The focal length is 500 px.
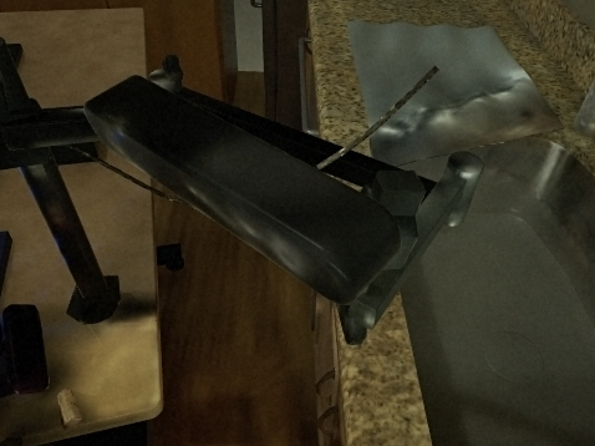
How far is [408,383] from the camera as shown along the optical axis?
0.542m

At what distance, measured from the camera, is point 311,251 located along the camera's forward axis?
0.169m

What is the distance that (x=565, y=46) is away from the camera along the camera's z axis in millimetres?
1108

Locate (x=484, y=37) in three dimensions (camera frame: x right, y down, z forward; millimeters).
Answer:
(464, -458, 1204)

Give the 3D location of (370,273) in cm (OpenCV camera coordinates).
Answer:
(2.6, 1.8, 17.4)

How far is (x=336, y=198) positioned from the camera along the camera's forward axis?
0.595ft

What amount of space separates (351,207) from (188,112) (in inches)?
3.83

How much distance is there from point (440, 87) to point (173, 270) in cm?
120.6

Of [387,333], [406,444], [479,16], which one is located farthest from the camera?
[479,16]

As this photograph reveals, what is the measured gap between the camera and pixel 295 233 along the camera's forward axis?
6.84 inches

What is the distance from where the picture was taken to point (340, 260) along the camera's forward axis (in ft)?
0.544

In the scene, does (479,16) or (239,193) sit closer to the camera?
(239,193)

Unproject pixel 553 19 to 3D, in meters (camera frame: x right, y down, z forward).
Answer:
(0.618, -0.492, 1.161)

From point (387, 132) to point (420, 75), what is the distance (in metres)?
0.237

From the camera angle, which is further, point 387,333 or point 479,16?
point 479,16

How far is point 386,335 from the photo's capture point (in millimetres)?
586

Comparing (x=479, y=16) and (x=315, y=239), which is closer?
(x=315, y=239)

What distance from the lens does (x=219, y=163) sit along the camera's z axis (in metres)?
0.204

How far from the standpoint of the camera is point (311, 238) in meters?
0.171

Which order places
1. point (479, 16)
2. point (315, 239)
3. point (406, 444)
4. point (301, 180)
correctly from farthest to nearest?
point (479, 16), point (406, 444), point (301, 180), point (315, 239)

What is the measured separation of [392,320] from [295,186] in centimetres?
44.9

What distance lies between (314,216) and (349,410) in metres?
0.404

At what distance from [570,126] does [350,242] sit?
0.944 metres
